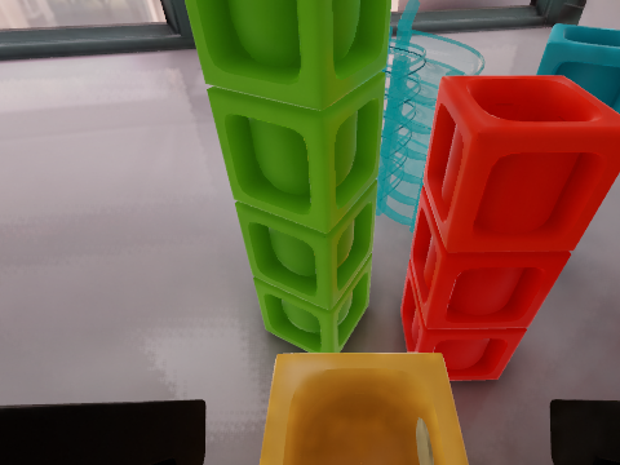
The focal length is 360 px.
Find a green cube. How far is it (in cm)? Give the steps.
Location: (301, 184)
Opposite edges: (224, 164), (380, 149)
Size in the image = √((380 − 224)² + (164 − 149)²) = 157 px
Physical size ≈ 5.9 cm
Distance = focal length × physical size / size in the image = 360 × 5.9 / 157 = 13.5 cm
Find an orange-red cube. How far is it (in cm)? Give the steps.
Location: (481, 282)
Opposite edges: (410, 250), (539, 308)
Size in the image = √((539 − 410)² + (308 − 250)²) = 141 px
Physical size ≈ 5.8 cm
Distance = focal length × physical size / size in the image = 360 × 5.8 / 141 = 14.8 cm
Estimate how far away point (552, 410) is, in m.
0.084
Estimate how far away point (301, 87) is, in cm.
9.5
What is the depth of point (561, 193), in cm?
11.4
